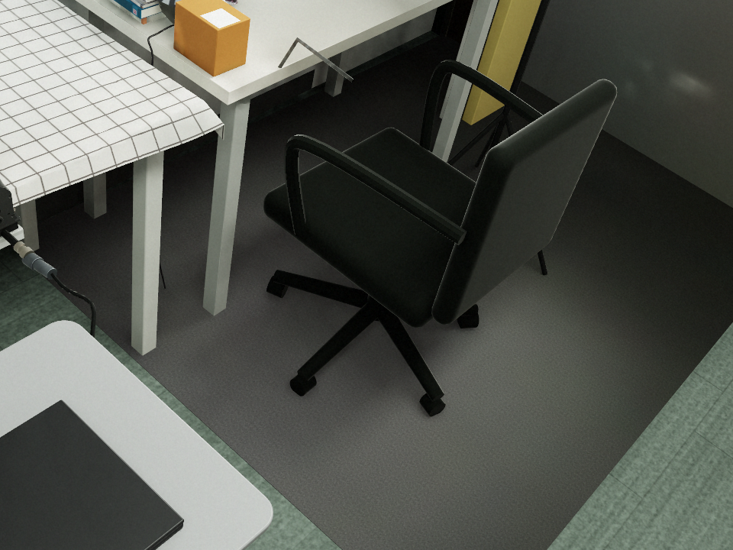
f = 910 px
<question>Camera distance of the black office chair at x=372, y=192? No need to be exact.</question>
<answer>About 2.1 m</answer>
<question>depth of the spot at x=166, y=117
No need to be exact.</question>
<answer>About 1.7 m</answer>
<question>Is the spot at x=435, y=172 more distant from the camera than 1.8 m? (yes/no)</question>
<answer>Yes</answer>
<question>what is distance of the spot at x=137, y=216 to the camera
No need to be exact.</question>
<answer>About 1.9 m</answer>
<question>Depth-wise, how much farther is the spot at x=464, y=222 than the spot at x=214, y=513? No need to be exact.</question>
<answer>About 0.6 m</answer>
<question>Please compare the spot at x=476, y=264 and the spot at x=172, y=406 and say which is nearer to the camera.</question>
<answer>The spot at x=476, y=264</answer>
